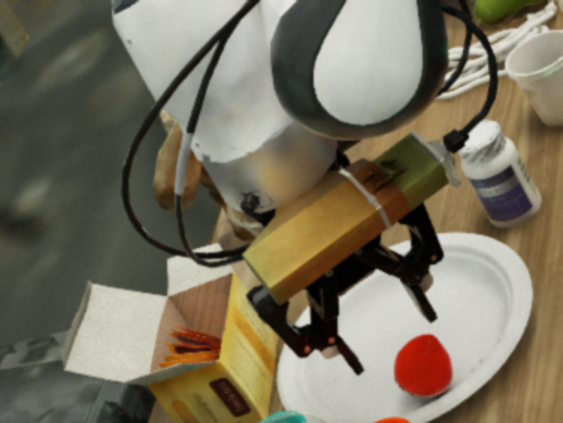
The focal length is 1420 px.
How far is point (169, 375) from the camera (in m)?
1.123
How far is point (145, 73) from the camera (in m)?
0.879
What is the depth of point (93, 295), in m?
1.215
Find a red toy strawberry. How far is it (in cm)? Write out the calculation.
Pixel: (424, 356)
Edge pixels: (423, 334), (423, 397)
Apparent size = 397 − 334 = 63 px
True size ≈ 4.6 cm
Distance from the camera = focal length × true size / apparent size = 1420 × 4.6 / 63 = 103.7 cm
